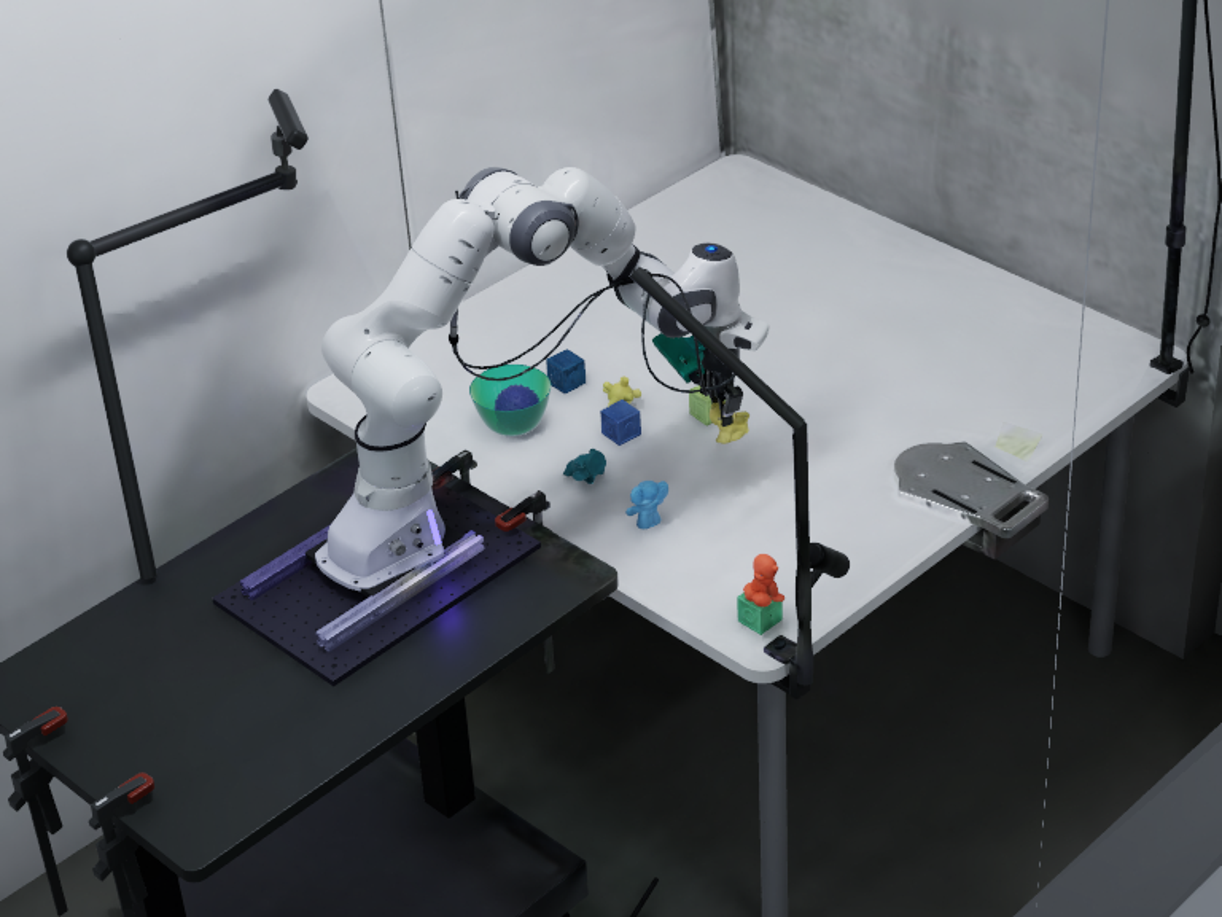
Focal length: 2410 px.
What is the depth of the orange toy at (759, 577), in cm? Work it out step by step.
True size: about 8.5 cm
Edge pixels: (755, 556), (766, 606)
Apparent size = sqrt((766 - 755)^2 + (606 - 556)^2) = 51 px
Depth = focal length * true size / apparent size = 2410 * 8.5 / 51 = 401.7 cm
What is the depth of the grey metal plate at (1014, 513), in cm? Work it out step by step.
True size: about 27.0 cm
Edge pixels: (901, 452), (1026, 534)
Apparent size = sqrt((1026 - 901)^2 + (534 - 452)^2) = 149 px
Depth = focal length * true size / apparent size = 2410 * 27.0 / 149 = 436.7 cm
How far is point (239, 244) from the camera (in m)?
4.355
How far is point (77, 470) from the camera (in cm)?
430.0
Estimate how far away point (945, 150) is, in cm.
480.3
